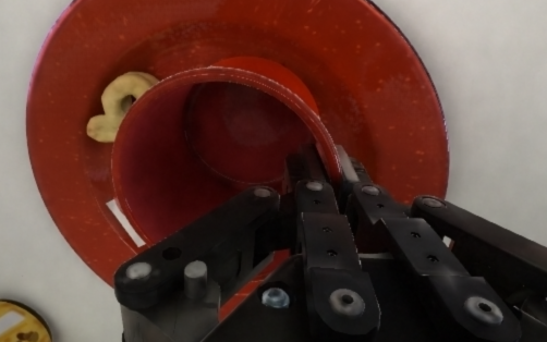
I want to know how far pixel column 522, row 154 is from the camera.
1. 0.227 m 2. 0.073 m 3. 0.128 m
1
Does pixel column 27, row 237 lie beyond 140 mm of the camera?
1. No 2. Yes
2
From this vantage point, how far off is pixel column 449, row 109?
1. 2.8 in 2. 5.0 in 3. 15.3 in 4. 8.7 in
4
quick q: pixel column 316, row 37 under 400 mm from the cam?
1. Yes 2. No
1
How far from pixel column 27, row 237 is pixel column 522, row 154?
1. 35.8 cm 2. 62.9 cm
1
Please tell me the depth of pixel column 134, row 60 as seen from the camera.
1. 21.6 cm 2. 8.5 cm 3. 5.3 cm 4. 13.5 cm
1
